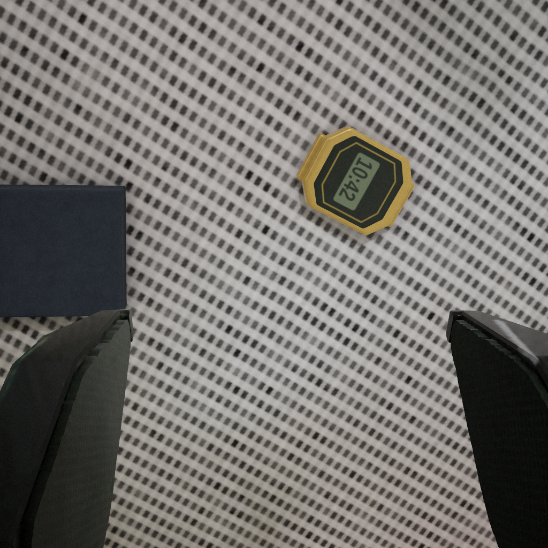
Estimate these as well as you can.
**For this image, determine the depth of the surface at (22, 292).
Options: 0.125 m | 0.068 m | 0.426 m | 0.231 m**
0.231 m

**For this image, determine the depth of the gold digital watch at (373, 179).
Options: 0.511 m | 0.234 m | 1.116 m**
0.234 m

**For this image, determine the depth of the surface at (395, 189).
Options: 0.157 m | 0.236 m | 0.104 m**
0.236 m

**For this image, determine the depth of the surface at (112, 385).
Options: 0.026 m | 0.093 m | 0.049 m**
0.093 m

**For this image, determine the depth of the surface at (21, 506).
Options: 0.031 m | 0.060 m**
0.060 m

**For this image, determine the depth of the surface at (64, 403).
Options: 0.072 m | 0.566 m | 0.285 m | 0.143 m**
0.072 m

